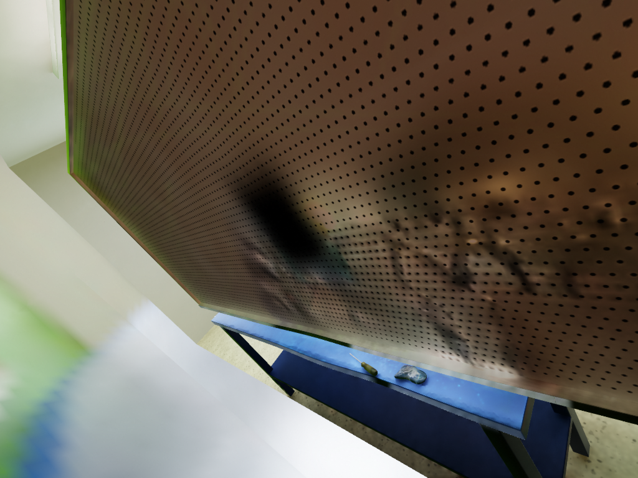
(1) What is the distance between the camera and pixel (390, 314)?
a. 62 cm b. 97 cm
Solution: a
(2) How far away from the viewer does pixel (225, 271) sit?
a. 108 cm b. 76 cm
Solution: a
(3) Does the camera see pixel (563, 240) from a shorter distance than pixel (565, 162)?
a. Yes b. No
Solution: b
(4) For my depth test, please say which of pixel (587, 431) and pixel (345, 274) is the farther object.
a. pixel (345, 274) b. pixel (587, 431)
Solution: b
(5) If I'm looking through this camera, how far away is pixel (135, 58)?
a. 54 cm b. 212 cm c. 107 cm d. 419 cm
Solution: a
